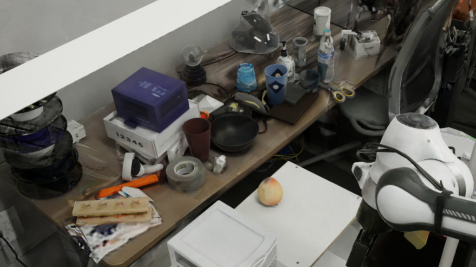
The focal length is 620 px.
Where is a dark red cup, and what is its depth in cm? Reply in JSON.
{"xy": [196, 143], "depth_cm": 196.7}
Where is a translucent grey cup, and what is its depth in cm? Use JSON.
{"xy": [298, 51], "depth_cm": 241.2}
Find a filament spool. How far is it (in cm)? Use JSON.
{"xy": [47, 115], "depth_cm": 178.1}
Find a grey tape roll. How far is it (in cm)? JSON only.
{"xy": [180, 167], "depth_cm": 197.8}
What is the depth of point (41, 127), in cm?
173.9
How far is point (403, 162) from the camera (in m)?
1.038
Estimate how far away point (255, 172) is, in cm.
308.4
